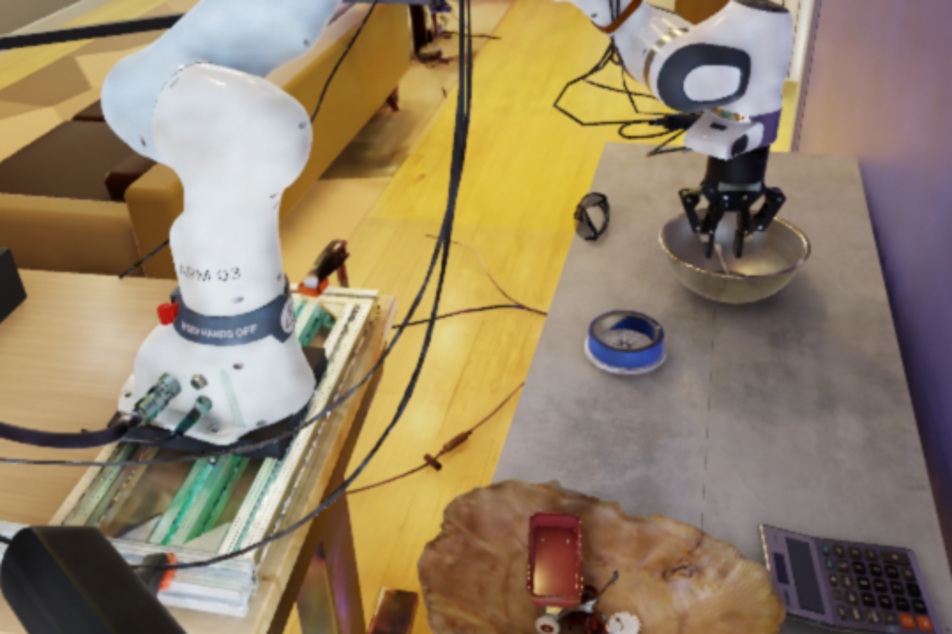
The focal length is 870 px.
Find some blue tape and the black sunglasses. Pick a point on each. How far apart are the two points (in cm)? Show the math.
Blue tape: pixel (631, 322), depth ≈ 117.0 cm
Black sunglasses: pixel (597, 198), depth ≈ 149.2 cm
Offset in the image plane ≈ 18.9 cm
Depth offset = 149.2 - 117.0 = 32.2 cm
Straight-line distance = sqrt(offset in the image plane^2 + depth offset^2) = sqrt(18.9^2 + 32.2^2) = 37.3 cm
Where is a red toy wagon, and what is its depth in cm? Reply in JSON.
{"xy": [551, 541], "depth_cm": 84.5}
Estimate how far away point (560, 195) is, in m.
3.18
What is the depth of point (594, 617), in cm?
79.6
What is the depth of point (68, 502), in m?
0.91
